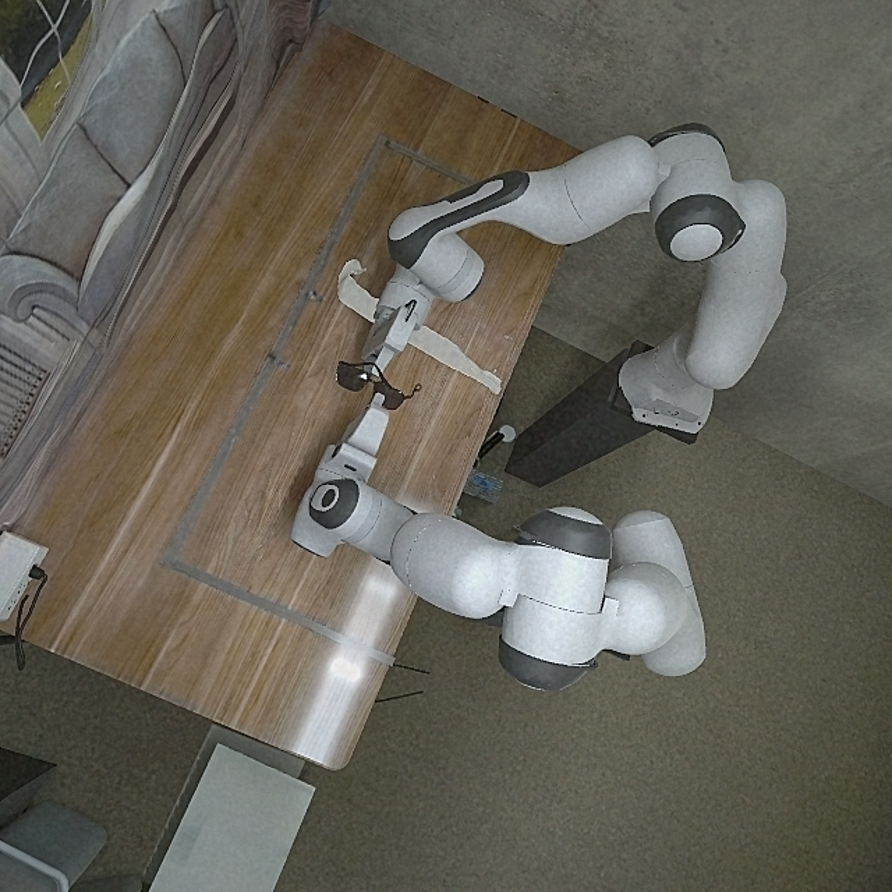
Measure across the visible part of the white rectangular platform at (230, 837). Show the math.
True span ≈ 27.2 cm
Edges: (184, 816), (284, 862)
Span in the image = √((284 - 184)² + (862 - 816)²) = 110 px
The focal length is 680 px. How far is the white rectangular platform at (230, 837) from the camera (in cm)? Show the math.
Depth = focal length × true span / span in the image = 680 × 27.2 / 110 = 168.1 cm
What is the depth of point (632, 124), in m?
1.537
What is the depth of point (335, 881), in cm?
199.2
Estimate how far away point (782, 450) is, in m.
2.571
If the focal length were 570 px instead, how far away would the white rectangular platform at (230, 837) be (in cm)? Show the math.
Depth = focal length × true span / span in the image = 570 × 27.2 / 110 = 140.9 cm
